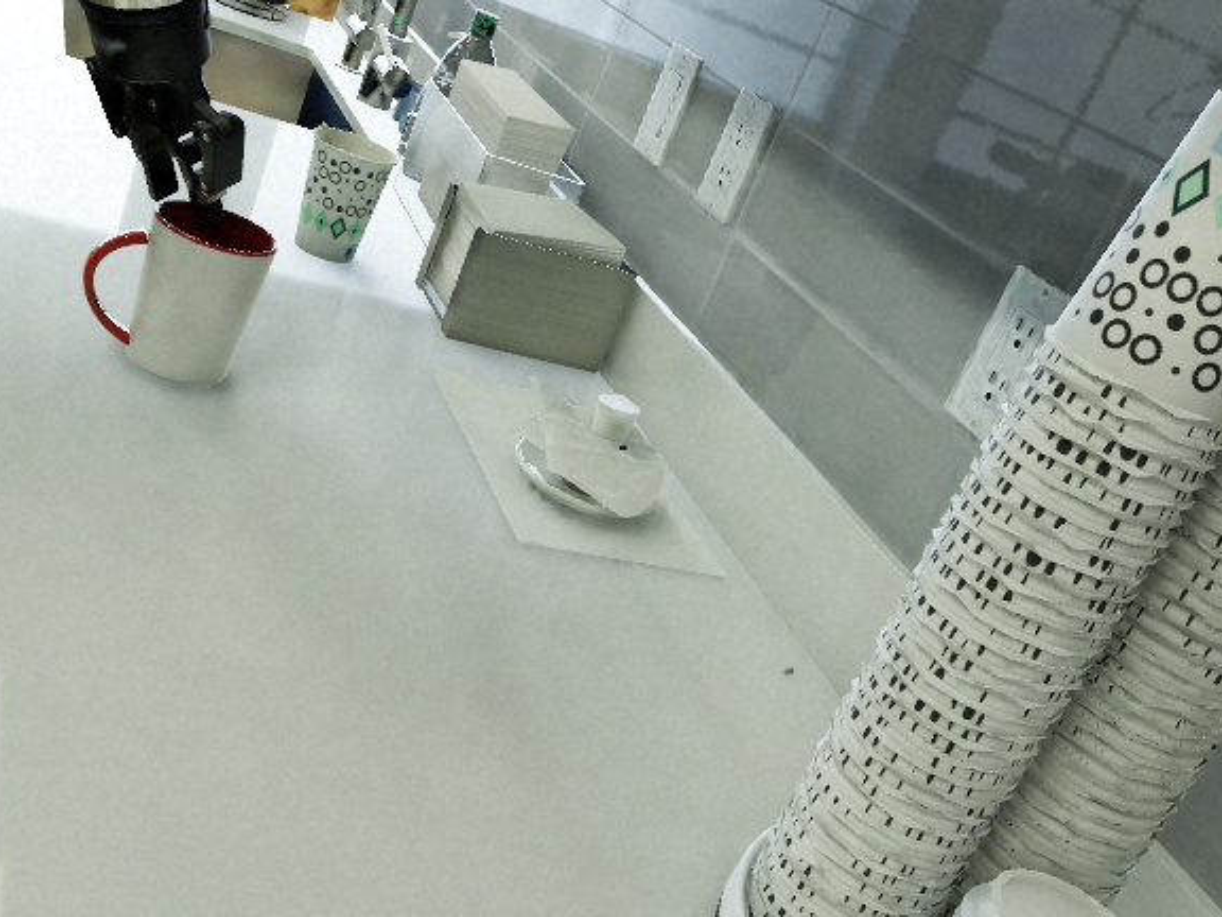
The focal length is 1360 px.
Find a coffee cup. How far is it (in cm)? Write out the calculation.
Location: (351, 204)
Endpoints: (306, 252), (360, 136)
Size in the image = √((360 − 306)² + (252 − 136)²) = 128 px
Physical size ≈ 13.4 cm
Distance from the camera = focal length × physical size ÷ size in the image = 1360 × 13.4 ÷ 128 = 142.4 cm
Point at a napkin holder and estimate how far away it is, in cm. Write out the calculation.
Location: (514, 287)
Endpoints: (426, 250), (614, 331)
Size in the image = √((614 − 426)² + (331 − 250)²) = 205 px
Physical size ≈ 20.8 cm
Distance from the camera = focal length × physical size ÷ size in the image = 1360 × 20.8 ÷ 205 = 138.0 cm
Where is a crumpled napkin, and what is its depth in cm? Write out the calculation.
Location: (563, 427)
Endpoints: (541, 416), (659, 491)
Size in the image = √((659 − 541)² + (491 − 416)²) = 140 px
Physical size ≈ 10.8 cm
Distance from the camera = focal length × physical size ÷ size in the image = 1360 × 10.8 ÷ 140 = 104.9 cm
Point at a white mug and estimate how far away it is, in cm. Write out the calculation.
Location: (196, 344)
Endpoints: (91, 252), (250, 317)
Size in the image = √((250 − 91)² + (317 − 252)²) = 172 px
Physical size ≈ 11.5 cm
Distance from the camera = focal length × physical size ÷ size in the image = 1360 × 11.5 ÷ 172 = 90.9 cm
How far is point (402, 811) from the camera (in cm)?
66.9
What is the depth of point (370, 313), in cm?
127.0
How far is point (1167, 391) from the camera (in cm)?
53.5
